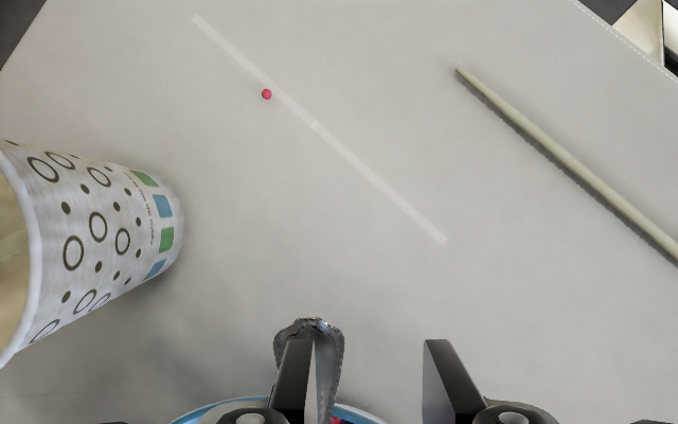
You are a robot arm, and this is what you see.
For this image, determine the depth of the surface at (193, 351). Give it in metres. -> 0.273 metres
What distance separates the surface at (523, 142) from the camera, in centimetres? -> 23.1 centimetres
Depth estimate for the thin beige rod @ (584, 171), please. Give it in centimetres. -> 22.1 centimetres
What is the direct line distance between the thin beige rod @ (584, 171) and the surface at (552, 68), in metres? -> 0.046 metres
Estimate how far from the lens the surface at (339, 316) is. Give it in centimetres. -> 25.4 centimetres
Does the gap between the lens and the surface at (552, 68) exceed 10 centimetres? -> yes
